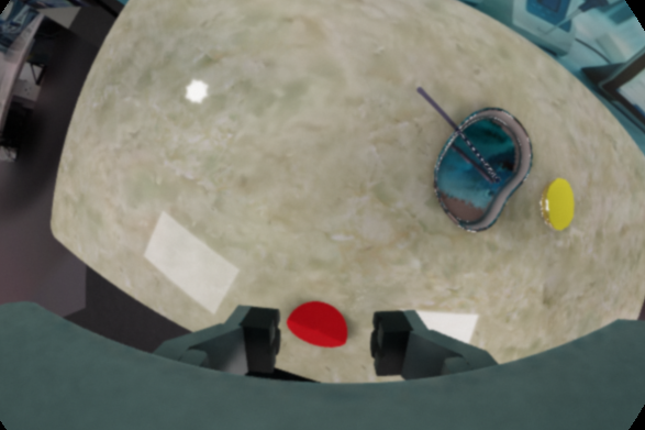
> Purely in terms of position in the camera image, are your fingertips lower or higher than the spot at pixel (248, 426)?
In the camera image, the fingertips appear higher than the spot at pixel (248, 426).
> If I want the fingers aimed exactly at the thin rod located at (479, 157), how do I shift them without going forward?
Approximately 20.4 cm right and 9.6 cm up.
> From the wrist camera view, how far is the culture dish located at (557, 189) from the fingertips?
Around 43.6 cm to the culture dish located at (557, 189).
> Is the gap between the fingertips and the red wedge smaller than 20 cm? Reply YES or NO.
NO
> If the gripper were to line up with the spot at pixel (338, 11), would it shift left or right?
Right, no doubt.
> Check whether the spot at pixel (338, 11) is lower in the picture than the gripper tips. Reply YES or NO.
NO.
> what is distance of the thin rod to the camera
About 29.4 cm from the camera.
